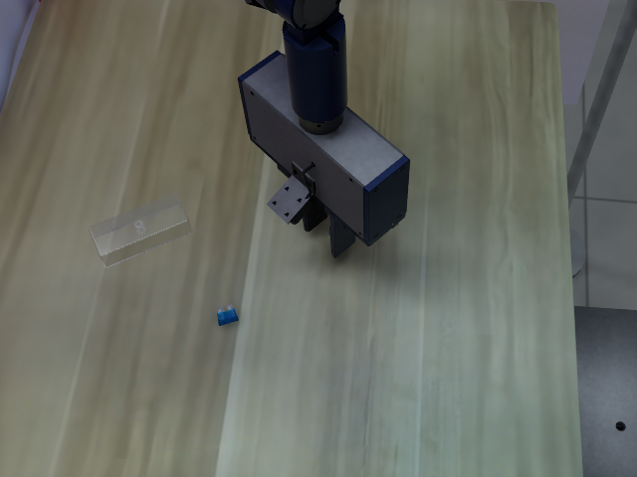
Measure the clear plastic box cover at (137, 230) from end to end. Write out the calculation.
True size ≈ 9.2 cm
Endpoints: (95, 248), (184, 211)
Size in the image = √((184 − 95)² + (248 − 211)²) = 96 px
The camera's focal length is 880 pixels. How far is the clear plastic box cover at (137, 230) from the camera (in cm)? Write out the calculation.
Depth = focal length × true size / size in the image = 880 × 9.2 / 96 = 84.3 cm
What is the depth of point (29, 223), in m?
0.884
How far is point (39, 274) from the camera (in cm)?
85.3
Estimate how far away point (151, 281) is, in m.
0.843
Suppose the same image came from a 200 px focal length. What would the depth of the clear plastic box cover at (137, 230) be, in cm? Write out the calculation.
Depth = focal length × true size / size in the image = 200 × 9.2 / 96 = 19.2 cm
